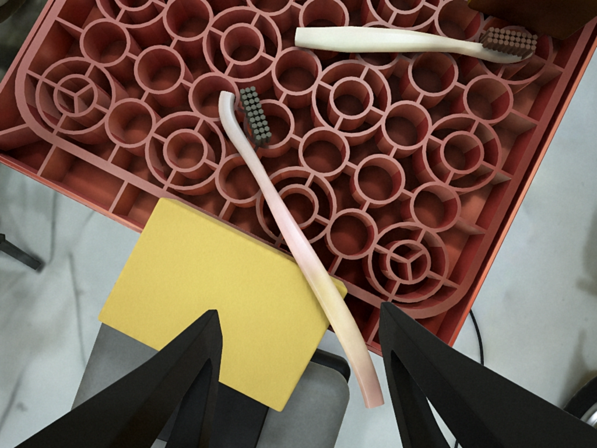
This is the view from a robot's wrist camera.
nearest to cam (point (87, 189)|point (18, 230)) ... point (87, 189)
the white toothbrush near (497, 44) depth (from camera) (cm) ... 19.6
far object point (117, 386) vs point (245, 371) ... point (245, 371)
